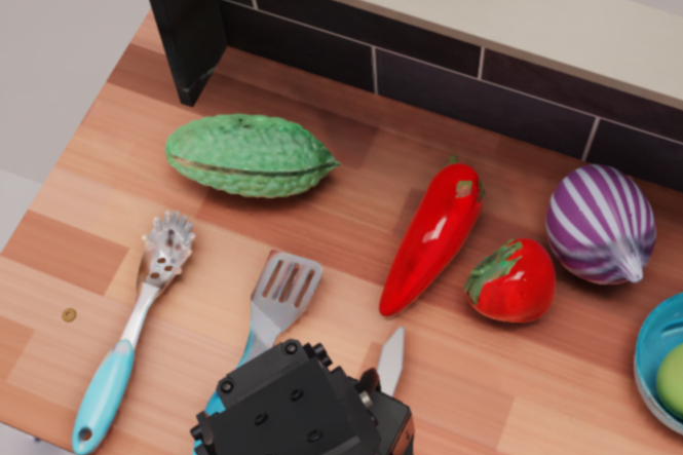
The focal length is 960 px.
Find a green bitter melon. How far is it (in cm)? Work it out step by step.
Pixel: (264, 148)
Opposite edges: (164, 151), (334, 160)
Span in the image = √((334 - 164)² + (160 - 151)²) = 170 px
True span ≈ 9.0 cm
Depth = focal length × true span / span in the image = 960 × 9.0 / 170 = 50.8 cm
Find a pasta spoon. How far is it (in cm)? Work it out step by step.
Pixel: (108, 377)
Opposite edges: (71, 446), (179, 217)
Span in the image = √((179 - 71)² + (446 - 217)²) = 253 px
True span ≈ 12.6 cm
Depth = focal length × true span / span in the image = 960 × 12.6 / 253 = 47.8 cm
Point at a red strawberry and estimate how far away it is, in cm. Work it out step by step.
Pixel: (522, 262)
Opposite edges: (479, 312), (550, 258)
Span in the image = √((550 - 479)² + (312 - 258)²) = 89 px
True span ≈ 4.4 cm
Depth = focal length × true span / span in the image = 960 × 4.4 / 89 = 47.5 cm
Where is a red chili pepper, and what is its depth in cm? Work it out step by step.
Pixel: (422, 261)
Opposite edges: (397, 313), (470, 167)
Span in the image = √((470 - 397)² + (313 - 167)²) = 163 px
True span ≈ 8.4 cm
Depth = focal length × true span / span in the image = 960 × 8.4 / 163 = 49.5 cm
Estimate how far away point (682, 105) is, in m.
0.399
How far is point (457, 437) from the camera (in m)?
0.468
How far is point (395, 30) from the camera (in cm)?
48.6
